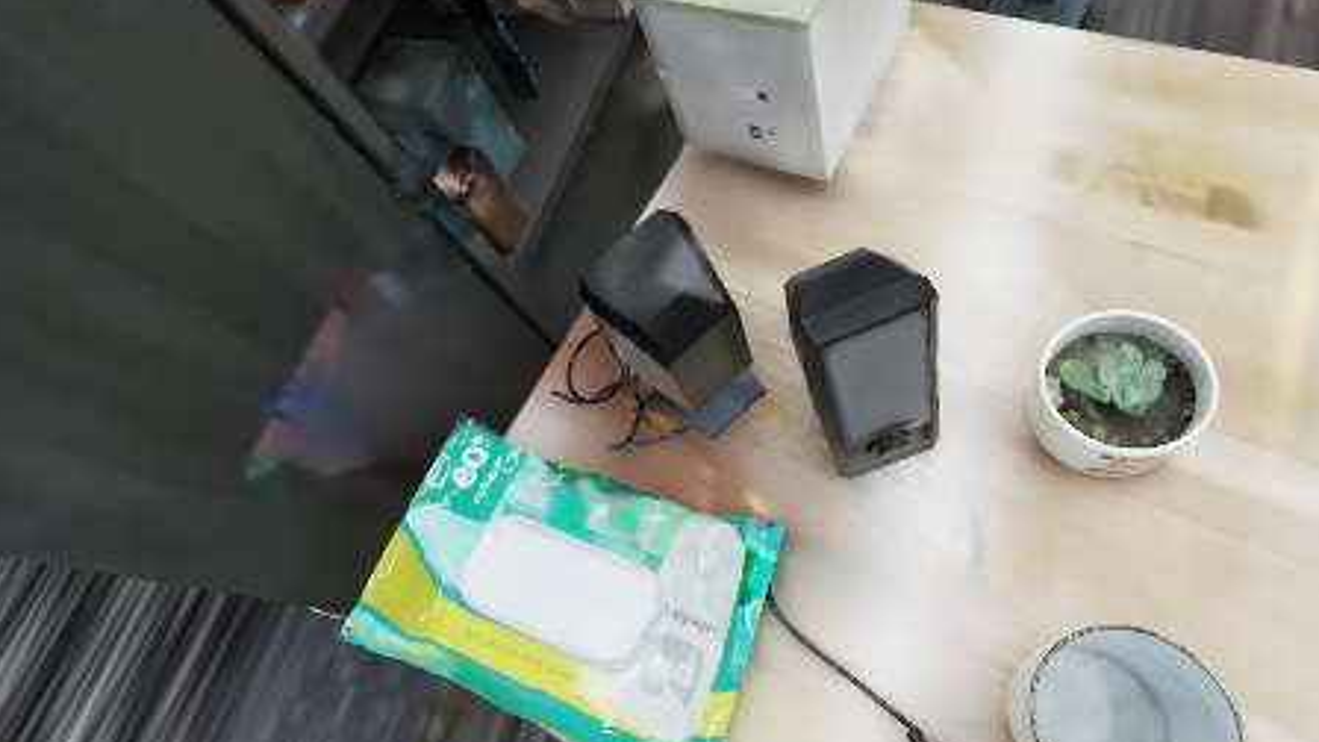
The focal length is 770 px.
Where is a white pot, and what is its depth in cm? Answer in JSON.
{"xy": [1123, 416], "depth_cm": 40.8}
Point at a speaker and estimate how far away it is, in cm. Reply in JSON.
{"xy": [858, 387], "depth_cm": 37.4}
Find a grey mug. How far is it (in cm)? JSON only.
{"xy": [1084, 705], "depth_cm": 38.9}
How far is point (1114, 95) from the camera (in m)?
0.522
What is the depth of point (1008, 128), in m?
0.536
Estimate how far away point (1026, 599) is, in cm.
42.1
